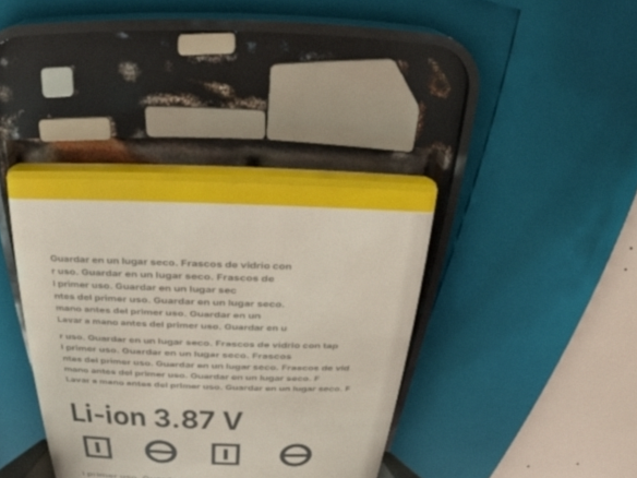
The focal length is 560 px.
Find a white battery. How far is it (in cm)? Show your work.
Position in the image: (218, 379)
Endpoints: (33, 373), (402, 373)
Size in pixels = 402 − 33 = 369 px
Physical size ≈ 6.4 cm
Distance = focal length × physical size ÷ size in pixels = 560 × 6.4 ÷ 369 = 9.7 cm
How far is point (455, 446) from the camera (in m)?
0.129
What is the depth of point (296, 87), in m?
0.078
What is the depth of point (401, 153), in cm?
8.7
